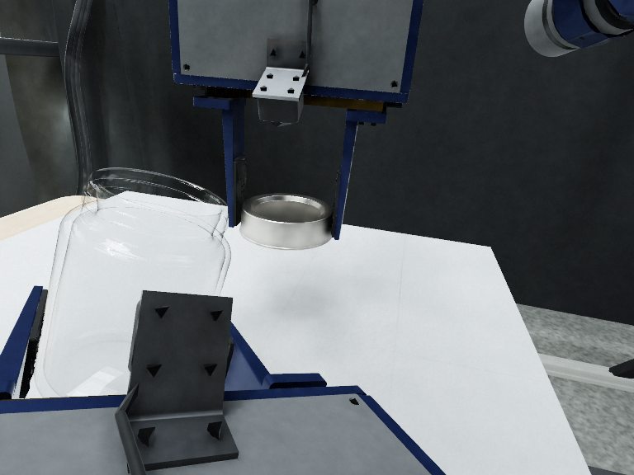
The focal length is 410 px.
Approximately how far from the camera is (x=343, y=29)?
24.3cm

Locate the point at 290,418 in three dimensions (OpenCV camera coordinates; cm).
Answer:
(-0.9, 5.9, 13.2)

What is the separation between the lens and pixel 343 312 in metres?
0.337

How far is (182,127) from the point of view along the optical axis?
1.388 meters

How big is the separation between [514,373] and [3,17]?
1419 millimetres

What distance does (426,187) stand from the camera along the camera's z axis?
1306 millimetres

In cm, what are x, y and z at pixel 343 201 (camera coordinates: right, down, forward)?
(1.9, -2.6, 29.2)

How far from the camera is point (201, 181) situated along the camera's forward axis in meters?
1.445

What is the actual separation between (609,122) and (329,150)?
2.564ft

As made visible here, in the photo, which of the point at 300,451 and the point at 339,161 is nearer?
the point at 300,451

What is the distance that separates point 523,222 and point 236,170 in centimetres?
121.0

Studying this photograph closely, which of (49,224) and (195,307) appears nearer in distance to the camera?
(195,307)

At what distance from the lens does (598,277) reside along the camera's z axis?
1279 millimetres

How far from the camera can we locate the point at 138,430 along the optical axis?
0.106 meters

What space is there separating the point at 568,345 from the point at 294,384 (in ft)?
4.898

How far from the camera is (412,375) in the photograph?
27.3 cm

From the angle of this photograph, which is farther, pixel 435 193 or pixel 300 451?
pixel 435 193
